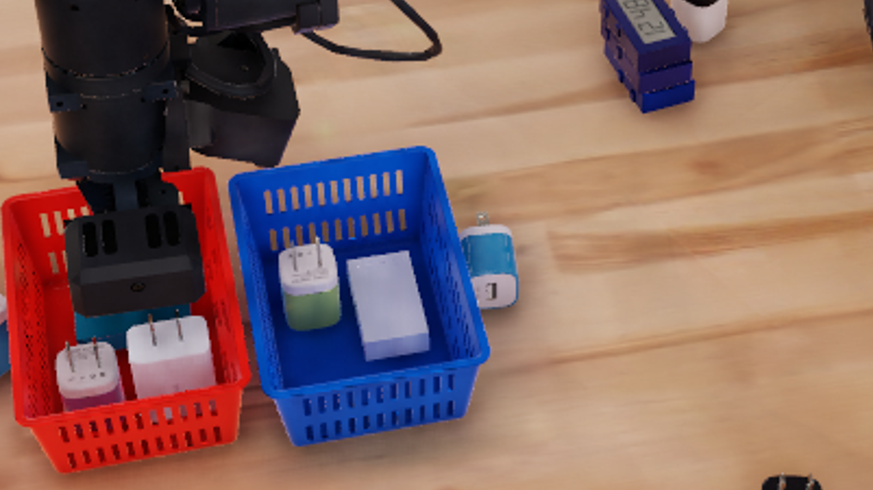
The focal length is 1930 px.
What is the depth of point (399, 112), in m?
1.123
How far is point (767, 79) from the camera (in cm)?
114.5
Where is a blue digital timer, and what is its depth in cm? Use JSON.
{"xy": [645, 77], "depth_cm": 110.3}
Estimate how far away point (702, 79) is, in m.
1.145
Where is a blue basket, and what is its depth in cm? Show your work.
Pixel: (427, 388)
Edge pixels: (248, 313), (469, 275)
Size in pixels = √((469 − 248)² + (313 − 275)²) = 224 px
Actual size ≈ 11.0 cm
Distance from the camera = focal length × actual size ÷ size in pixels = 1930 × 11.0 ÷ 224 = 94.8 cm
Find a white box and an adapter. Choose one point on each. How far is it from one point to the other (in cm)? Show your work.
White box: pixel (373, 290), depth ≈ 100.0 cm
Adapter: pixel (312, 284), depth ≈ 97.7 cm
Offset in the image plane ≈ 2.9 cm
Depth offset = 100.0 − 97.7 = 2.3 cm
Distance = √(offset in the image plane² + depth offset²) = √(2.9² + 2.3²) = 3.7 cm
